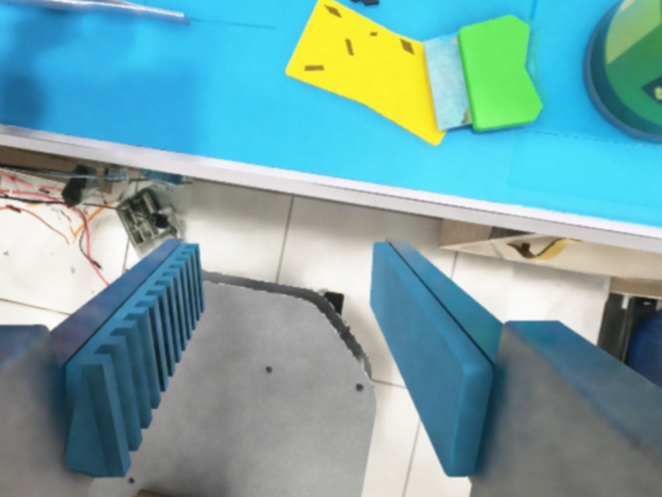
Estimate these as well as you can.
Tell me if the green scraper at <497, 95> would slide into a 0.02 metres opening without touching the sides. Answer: No.
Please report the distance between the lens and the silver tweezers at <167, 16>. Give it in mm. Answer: It's 174 millimetres away.
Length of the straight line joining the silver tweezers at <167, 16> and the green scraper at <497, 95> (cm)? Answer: Just about 14.8 centimetres.
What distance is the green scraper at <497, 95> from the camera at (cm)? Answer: Estimated at 15.5 centimetres.
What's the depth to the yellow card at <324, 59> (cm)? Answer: About 16.9 centimetres from the camera.
